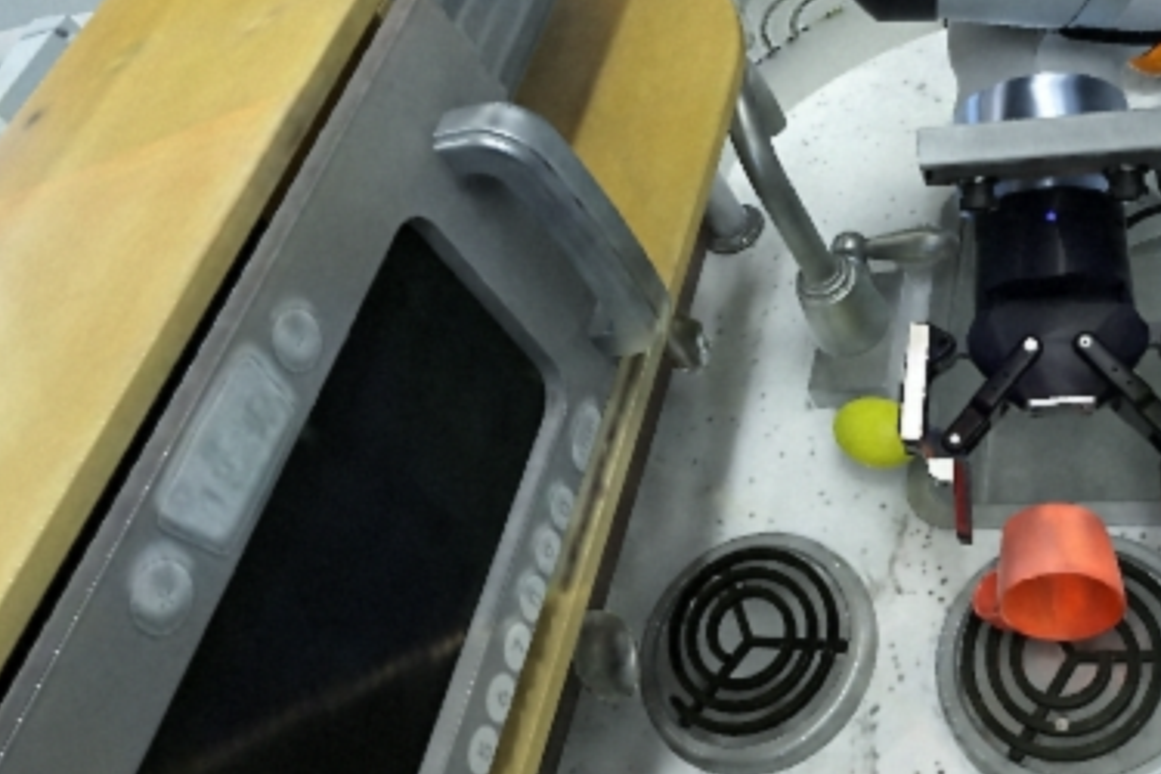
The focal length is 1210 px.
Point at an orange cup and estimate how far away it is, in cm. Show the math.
Pixel: (1051, 558)
Opposite edges: (1049, 504), (1049, 640)
Size in the image = 640 − 504 = 136 px
Physical size ≈ 6.5 cm
Depth = focal length × physical size / size in the image = 1210 × 6.5 / 136 = 57.8 cm
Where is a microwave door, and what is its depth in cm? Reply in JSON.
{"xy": [255, 599], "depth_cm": 30.3}
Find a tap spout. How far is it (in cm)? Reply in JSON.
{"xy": [769, 174], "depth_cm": 63.0}
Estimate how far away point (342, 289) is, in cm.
32.5
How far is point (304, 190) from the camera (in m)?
0.318
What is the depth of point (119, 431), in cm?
27.7
